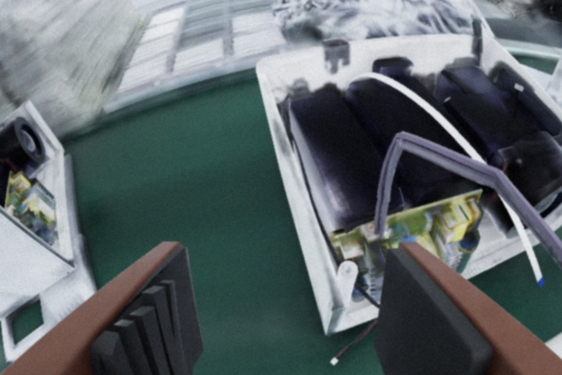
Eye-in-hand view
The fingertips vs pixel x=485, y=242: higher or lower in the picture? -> Lower.
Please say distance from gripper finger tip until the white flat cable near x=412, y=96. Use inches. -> About 6.7 in.
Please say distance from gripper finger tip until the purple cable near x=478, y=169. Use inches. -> About 2.6 in.
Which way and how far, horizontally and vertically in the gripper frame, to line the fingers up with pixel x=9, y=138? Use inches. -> Left: 12.6 in, then up: 2.7 in.
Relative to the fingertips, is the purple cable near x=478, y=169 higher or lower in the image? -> Higher.
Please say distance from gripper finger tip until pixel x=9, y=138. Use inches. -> About 15.0 in.
